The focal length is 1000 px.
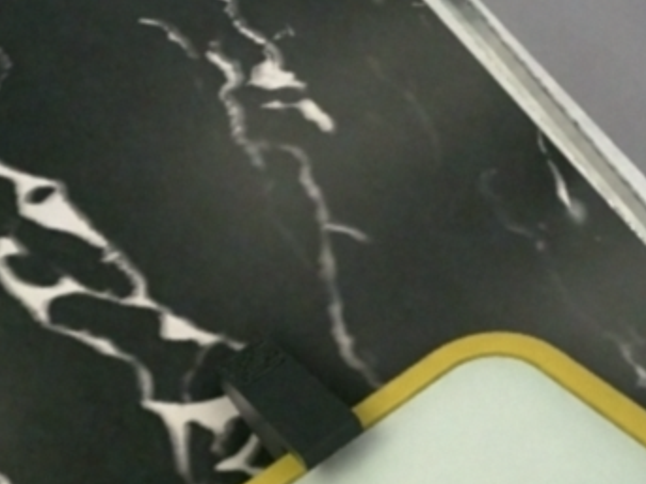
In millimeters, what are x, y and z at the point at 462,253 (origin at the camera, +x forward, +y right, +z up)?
(244, 34, -3)

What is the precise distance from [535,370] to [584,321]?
1.58 inches

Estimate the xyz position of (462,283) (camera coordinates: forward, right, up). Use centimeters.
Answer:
(24.0, 3.4, -1.0)

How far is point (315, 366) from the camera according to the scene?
0.752 ft

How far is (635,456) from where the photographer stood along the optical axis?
0.182 meters

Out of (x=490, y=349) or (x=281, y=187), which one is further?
(x=281, y=187)

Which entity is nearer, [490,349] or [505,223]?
[490,349]

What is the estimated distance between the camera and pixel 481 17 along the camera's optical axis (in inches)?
12.51

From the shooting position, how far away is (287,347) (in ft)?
0.757

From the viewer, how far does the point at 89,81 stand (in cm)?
25.5

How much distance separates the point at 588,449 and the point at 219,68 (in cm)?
13.6

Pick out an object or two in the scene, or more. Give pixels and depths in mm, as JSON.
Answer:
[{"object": "black whiteboard stand", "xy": [309, 413], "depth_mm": 196}]

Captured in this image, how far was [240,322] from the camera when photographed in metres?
0.232

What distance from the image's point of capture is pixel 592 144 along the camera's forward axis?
0.301m

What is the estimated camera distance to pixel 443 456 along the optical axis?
7.60 inches

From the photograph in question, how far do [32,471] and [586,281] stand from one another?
135 mm

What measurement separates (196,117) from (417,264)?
0.220ft
